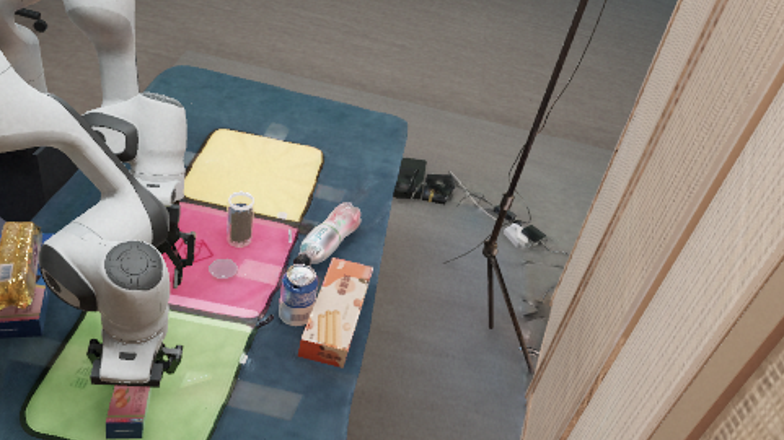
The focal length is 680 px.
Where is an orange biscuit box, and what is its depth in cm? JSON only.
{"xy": [331, 318], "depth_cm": 125.1}
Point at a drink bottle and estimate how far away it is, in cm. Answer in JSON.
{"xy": [313, 245], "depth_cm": 138.1}
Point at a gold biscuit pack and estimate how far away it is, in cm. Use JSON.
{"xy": [18, 287], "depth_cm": 112.1}
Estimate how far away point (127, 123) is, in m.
1.128
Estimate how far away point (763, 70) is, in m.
1.011
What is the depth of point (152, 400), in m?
1.107
